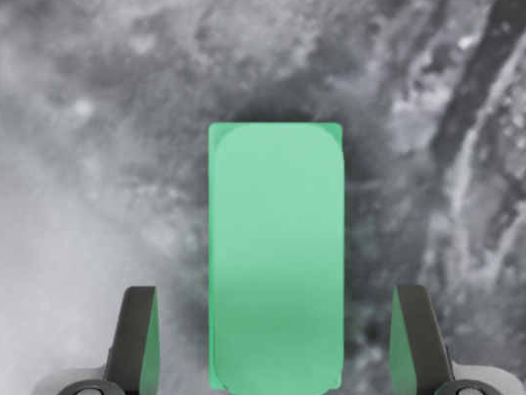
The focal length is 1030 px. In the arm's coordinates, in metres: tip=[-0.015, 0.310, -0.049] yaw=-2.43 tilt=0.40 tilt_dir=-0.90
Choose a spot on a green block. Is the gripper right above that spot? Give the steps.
Green block: at (270, 168)
Spot straight below the gripper: (274, 320)
Gap right in the image: about -0.001 m
Gap up in the image: about 0.033 m
Image right, in the arm's axes = (cos(yaw), sin(yaw)) = (cos(-2.43), sin(-2.43)) = (-0.757, -0.653)
Image up, in the arm's axes = (-sin(yaw), cos(yaw)) = (0.653, -0.757)
Move = gap right * image right + gap up * image up = -0.001 * (-0.757, -0.653) + 0.033 * (0.653, -0.757) = (0.022, -0.024) m
Target = tip + move = (-0.015, 0.310) + (0.022, -0.024) = (0.007, 0.286) m
Length of the move = sqrt(0.022^2 + (-0.024)^2) = 0.033 m
Lined up (within 0.02 m)? 0.033 >= 0.02, so no
